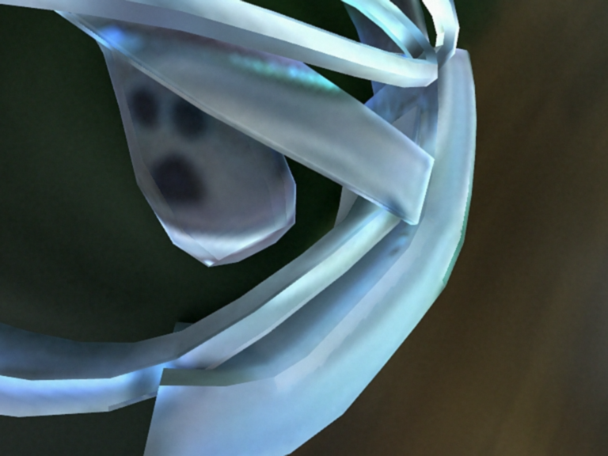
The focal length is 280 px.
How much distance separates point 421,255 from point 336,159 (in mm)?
43

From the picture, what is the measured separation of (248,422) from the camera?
2.55 inches

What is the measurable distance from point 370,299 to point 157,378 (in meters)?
0.06

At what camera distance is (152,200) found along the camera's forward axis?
3.62 inches

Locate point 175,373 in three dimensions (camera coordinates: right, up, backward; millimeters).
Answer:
(-30, -33, -65)

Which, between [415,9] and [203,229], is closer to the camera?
[203,229]

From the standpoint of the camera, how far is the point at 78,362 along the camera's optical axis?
6.9cm

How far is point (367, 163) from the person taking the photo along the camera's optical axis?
74 mm

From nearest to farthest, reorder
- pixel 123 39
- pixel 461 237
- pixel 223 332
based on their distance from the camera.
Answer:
1. pixel 123 39
2. pixel 223 332
3. pixel 461 237

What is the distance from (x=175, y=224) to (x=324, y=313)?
5.4 centimetres

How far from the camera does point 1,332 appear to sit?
0.07m

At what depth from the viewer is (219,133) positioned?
85 mm

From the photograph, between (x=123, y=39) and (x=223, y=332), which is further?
(x=223, y=332)

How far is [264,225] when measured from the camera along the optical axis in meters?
0.09

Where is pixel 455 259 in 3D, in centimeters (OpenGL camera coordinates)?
(5.1, -1.1, -9.5)

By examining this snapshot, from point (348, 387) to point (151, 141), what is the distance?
0.09 m

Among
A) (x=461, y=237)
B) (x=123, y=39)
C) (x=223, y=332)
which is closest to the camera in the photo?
(x=123, y=39)

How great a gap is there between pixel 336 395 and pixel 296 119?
70mm

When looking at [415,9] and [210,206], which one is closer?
[210,206]

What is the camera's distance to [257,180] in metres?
0.09

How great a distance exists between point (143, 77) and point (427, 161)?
92mm

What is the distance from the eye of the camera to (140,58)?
0.161ft

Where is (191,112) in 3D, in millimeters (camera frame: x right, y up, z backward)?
(-34, 35, -84)
